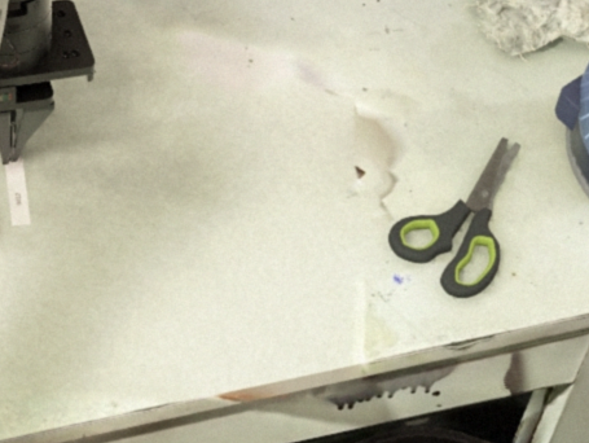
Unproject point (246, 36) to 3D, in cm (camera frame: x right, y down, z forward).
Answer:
(-3.5, -13.3, 122.0)

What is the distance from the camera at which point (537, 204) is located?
1.149 metres

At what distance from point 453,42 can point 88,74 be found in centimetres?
31.3

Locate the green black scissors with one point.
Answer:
(451, 226)

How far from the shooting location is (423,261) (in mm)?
1100

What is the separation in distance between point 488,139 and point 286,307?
0.211 m

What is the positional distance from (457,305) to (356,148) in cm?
14.3

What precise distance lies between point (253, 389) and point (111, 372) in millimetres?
87

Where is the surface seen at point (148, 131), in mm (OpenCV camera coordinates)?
(-100, -61, 1152)

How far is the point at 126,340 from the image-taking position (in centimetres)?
104.0

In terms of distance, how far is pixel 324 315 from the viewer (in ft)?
3.509

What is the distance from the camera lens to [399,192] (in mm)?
1142

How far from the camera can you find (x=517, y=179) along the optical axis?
1.161 m

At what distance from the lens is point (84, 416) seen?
3.285 feet

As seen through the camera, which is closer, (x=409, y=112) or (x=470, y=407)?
(x=409, y=112)

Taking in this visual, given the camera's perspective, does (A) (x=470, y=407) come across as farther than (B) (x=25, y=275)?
Yes

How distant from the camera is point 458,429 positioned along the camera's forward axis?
1569mm

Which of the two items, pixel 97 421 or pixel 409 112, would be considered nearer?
pixel 97 421
